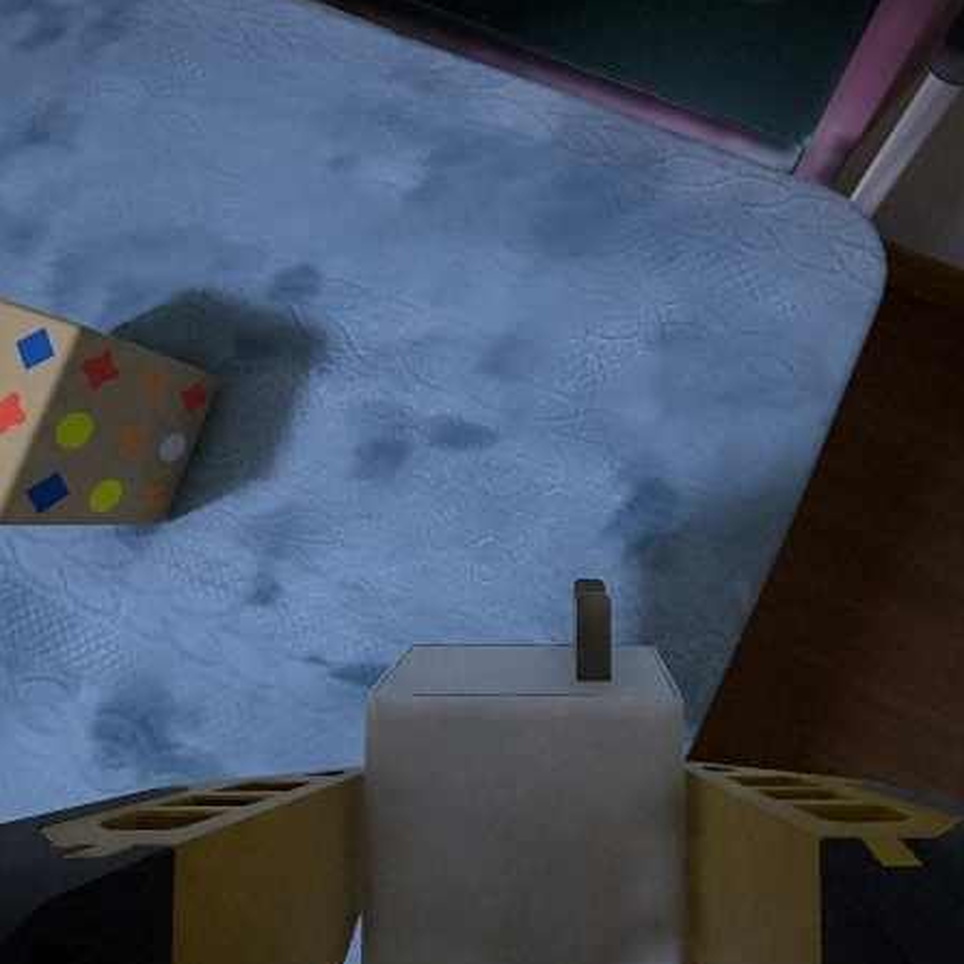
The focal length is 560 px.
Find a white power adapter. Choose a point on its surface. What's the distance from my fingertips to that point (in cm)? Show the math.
Where the fingertips would meet: pixel (528, 805), depth ≈ 10.6 cm
White power adapter: pixel (532, 885), depth ≈ 8.9 cm
Ahead = object depth − fingertip depth = 8.9 − 10.6 = -1.7 cm
Right of the fingertips ≈ 0.1 cm
Down from the fingertips ≈ 0.1 cm
Distance = √(ahead² + right² + down²) = √((-1.7)² + 0.1² + 0.1²) = 1.7 cm
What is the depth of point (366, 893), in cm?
8.9
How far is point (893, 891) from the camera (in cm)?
4.5
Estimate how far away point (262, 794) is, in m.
0.076
